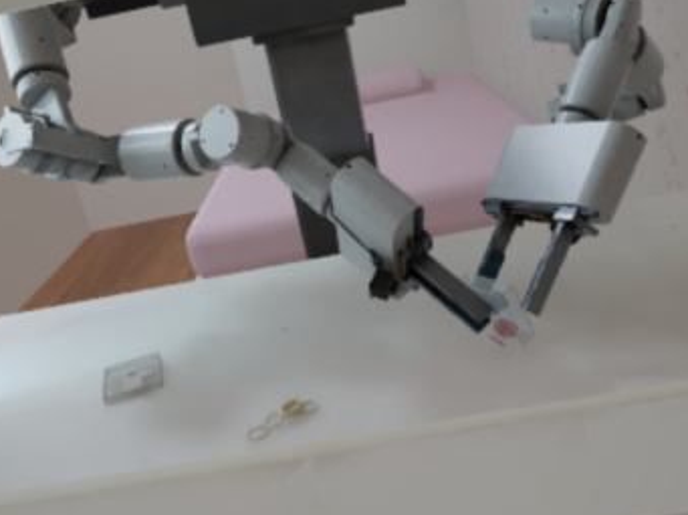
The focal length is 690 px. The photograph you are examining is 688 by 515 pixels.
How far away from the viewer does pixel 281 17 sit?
0.957m

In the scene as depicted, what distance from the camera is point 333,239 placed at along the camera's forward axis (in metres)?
1.103

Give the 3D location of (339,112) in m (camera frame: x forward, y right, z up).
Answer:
(1.032, -0.006, 0.219)

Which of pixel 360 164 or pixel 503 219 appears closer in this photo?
pixel 360 164

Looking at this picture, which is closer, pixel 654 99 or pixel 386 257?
pixel 386 257

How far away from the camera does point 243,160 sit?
0.751 meters

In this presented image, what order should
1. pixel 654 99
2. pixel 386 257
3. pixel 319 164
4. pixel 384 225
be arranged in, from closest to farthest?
pixel 384 225 < pixel 386 257 < pixel 319 164 < pixel 654 99

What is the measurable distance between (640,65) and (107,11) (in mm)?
737

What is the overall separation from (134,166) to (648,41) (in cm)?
63.4

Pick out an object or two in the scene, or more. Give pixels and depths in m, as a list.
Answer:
- clear plastic slab (134, 376): 0.785 m

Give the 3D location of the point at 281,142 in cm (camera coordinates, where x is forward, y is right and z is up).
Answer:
(78.0, -7.1, 13.1)

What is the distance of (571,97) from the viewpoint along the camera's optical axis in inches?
27.50

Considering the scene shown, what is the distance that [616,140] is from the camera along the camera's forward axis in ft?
2.082

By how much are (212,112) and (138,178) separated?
182mm

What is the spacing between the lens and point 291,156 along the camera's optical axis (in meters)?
0.772

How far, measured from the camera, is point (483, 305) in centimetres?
67.0

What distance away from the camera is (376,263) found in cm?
70.4

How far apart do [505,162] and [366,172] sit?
16.8cm
